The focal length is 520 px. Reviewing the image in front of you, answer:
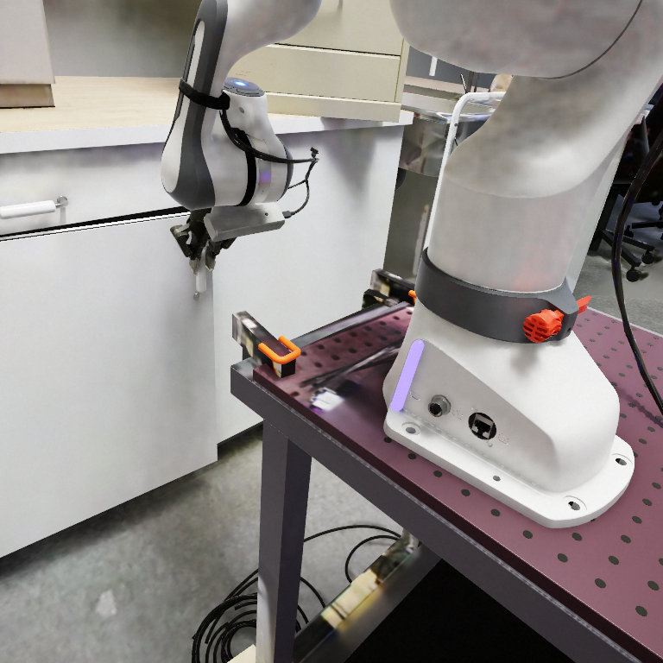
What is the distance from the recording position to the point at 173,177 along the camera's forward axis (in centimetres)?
67.2

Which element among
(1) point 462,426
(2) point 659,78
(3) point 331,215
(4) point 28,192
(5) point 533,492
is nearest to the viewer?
(2) point 659,78

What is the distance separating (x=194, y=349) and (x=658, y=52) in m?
0.938

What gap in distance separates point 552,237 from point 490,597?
71.2 cm

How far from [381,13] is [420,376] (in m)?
0.888

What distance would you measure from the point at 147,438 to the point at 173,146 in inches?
26.80

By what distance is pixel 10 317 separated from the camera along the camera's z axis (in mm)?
837

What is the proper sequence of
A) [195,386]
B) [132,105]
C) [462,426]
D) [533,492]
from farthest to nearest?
[195,386] → [132,105] → [462,426] → [533,492]

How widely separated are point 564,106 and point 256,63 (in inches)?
32.76

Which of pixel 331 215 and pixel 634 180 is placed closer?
pixel 634 180

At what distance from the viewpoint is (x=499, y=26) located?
10.97 inches

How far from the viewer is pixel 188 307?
104.5 cm

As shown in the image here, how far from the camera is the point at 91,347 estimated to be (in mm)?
949

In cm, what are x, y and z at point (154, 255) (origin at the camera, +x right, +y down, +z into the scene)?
(-32.0, -13.6, 94.8)

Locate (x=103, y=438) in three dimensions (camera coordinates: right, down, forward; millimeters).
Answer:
(-458, 216, 1053)

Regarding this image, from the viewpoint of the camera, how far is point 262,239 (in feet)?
3.823

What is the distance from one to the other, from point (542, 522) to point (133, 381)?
0.857 meters

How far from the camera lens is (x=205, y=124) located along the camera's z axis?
646 millimetres

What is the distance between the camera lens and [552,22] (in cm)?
28.3

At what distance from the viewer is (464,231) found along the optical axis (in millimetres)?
380

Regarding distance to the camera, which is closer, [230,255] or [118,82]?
[230,255]

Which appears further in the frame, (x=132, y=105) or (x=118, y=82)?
(x=118, y=82)

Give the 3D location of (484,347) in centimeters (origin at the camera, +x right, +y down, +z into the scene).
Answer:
(11.6, 1.2, 39.7)
